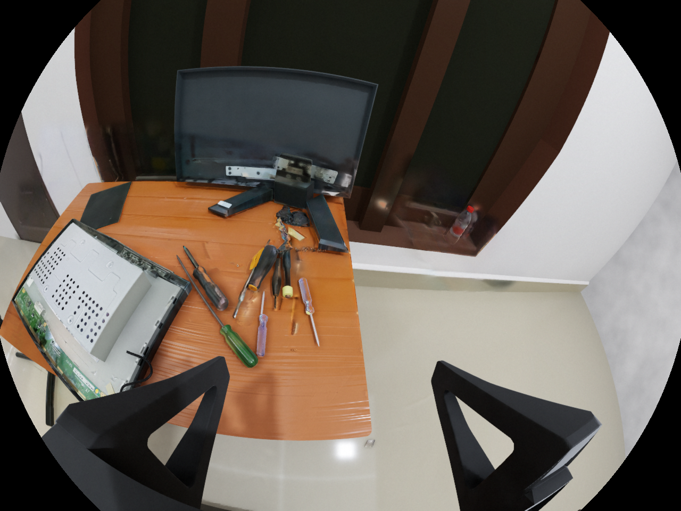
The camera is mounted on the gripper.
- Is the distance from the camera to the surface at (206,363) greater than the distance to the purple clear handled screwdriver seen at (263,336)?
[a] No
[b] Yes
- [a]
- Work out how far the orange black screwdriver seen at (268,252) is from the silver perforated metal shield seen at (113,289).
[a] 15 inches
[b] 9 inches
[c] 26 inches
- [b]
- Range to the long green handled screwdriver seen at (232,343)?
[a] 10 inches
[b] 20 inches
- [a]
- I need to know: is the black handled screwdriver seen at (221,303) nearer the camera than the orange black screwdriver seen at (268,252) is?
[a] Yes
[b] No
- [a]
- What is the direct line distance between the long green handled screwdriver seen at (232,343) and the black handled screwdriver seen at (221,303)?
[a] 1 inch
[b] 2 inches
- [b]
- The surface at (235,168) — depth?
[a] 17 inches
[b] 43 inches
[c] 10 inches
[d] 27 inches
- [a]
